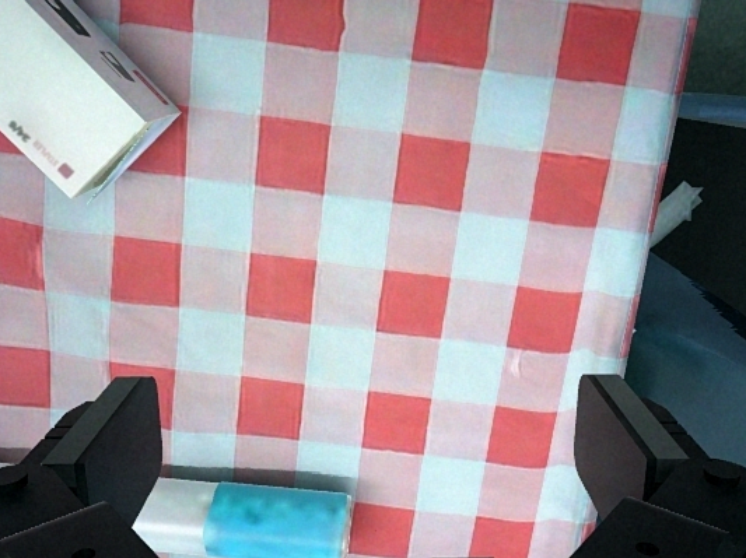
For alignment with the white box located at 23,55, is a rightward move of the end effector required? Yes or no?

no

Homework: given the wrist camera view, must the robot's hand move up or down to point directly at the white box located at 23,55? Answer in a sentence.

It's up.

After going 35 cm forward, am I still short of the white box located at 23,55? Yes or no?

no

How distant is the point at 164,280 from the gripper fingertips? Answer in a sentence.

I estimate 31.5 cm.

In the direction the fingers point, how far is the point at 599,260 ahead of the jaws? Answer in a sentence.

The point at 599,260 is 27.9 cm ahead.

